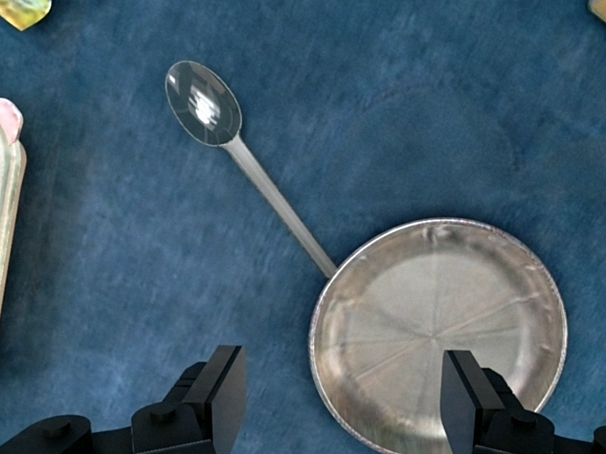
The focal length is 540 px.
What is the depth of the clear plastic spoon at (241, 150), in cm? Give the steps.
Actual size ≈ 12.1 cm
Edges: (171, 66), (327, 253)
Size in the image = √((327 − 171)² + (253 − 66)²) = 244 px
Distance = focal length × actual size ÷ size in the image = 540 × 12.1 ÷ 244 = 26.8 cm
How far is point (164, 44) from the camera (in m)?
0.27
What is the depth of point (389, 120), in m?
0.28
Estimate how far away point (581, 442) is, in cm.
11.1
